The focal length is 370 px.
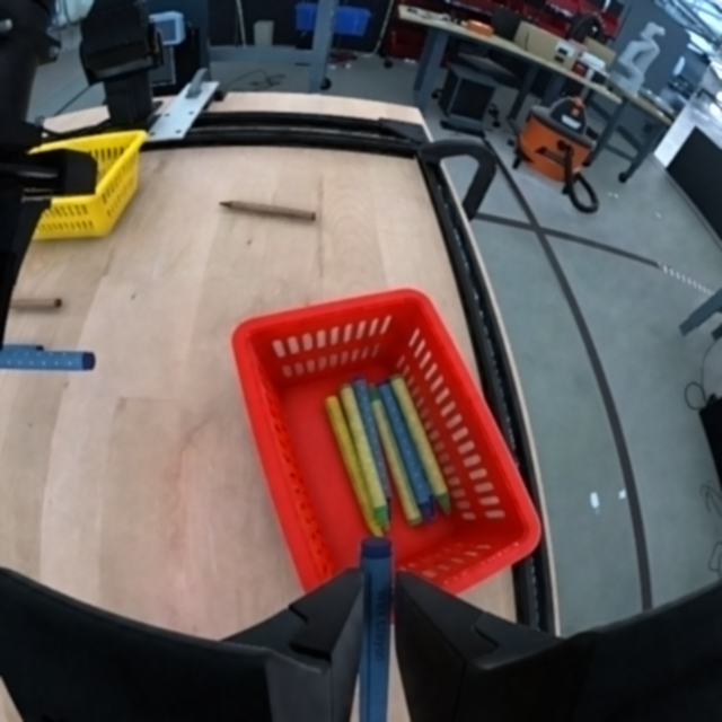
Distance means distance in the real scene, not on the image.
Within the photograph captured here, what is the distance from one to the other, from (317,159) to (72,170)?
285mm

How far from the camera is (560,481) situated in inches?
44.39

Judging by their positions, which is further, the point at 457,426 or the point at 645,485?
the point at 645,485

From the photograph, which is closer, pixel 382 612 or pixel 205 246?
pixel 382 612

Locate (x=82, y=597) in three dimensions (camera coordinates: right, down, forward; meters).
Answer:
(-0.163, 0.139, 0.142)

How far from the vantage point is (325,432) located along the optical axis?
22.0 centimetres

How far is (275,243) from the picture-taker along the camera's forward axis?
29.2cm

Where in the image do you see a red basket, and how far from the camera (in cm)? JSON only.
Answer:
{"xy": [285, 422], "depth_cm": 21.9}

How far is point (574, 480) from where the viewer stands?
1138 millimetres

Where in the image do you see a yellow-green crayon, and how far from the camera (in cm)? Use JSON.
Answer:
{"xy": [377, 502], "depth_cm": 19.1}

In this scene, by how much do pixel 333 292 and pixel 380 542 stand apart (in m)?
0.221

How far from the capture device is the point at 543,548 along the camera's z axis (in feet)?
0.622

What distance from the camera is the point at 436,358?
0.667 ft

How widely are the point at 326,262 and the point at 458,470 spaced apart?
18.9 centimetres

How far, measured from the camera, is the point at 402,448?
0.210m

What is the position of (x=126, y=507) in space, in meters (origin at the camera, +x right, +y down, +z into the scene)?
(-0.138, 0.086, 0.176)

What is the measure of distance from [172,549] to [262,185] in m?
0.322

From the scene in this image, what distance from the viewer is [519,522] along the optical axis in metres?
0.159

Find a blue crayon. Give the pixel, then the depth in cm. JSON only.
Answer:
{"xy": [415, 487], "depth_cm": 20.0}

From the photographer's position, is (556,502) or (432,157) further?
(556,502)
